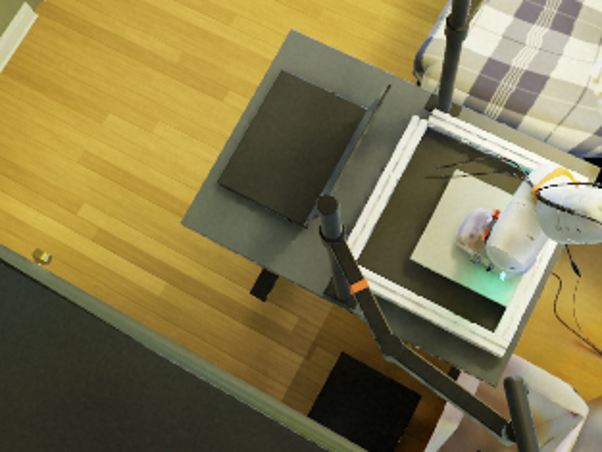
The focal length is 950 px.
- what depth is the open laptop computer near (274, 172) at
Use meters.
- That's 2.49 m.
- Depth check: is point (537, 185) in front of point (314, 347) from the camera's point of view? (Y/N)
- Y
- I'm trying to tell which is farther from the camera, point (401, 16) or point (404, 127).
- It's point (401, 16).
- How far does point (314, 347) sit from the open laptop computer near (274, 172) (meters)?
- Close to 0.96 m.
